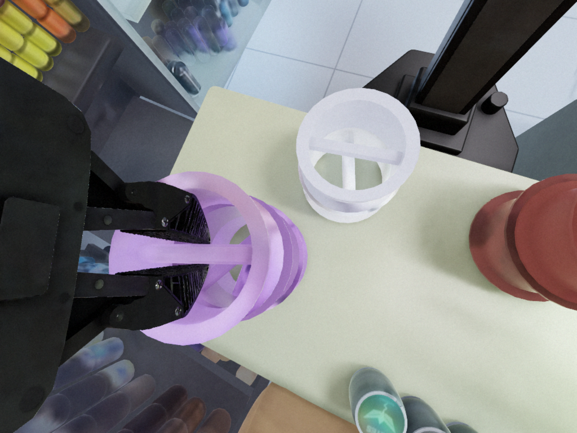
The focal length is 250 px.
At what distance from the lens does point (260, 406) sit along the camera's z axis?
29.2 cm

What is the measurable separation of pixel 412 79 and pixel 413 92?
129mm

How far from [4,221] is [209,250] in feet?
0.434

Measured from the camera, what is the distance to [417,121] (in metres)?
0.795

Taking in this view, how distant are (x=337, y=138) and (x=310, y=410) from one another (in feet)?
1.199

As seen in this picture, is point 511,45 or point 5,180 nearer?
point 5,180

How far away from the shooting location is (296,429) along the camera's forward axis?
0.276 meters

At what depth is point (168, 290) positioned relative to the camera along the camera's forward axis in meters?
0.129

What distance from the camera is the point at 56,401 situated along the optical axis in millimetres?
416

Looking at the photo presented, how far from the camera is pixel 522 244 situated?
26.7 centimetres

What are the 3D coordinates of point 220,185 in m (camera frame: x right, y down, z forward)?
(-0.048, -0.022, 0.176)

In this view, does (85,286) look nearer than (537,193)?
Yes

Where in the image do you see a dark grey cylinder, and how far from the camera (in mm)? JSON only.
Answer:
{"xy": [373, 415], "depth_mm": 274}

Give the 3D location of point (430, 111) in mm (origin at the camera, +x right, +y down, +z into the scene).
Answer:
(420, -308, 741)

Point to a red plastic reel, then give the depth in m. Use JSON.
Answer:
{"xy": [501, 219], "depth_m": 0.308}

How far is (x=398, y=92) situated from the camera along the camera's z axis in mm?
847

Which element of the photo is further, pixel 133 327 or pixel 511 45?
pixel 511 45

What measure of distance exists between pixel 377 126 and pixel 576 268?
22.7cm

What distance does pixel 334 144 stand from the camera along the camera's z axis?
273 millimetres
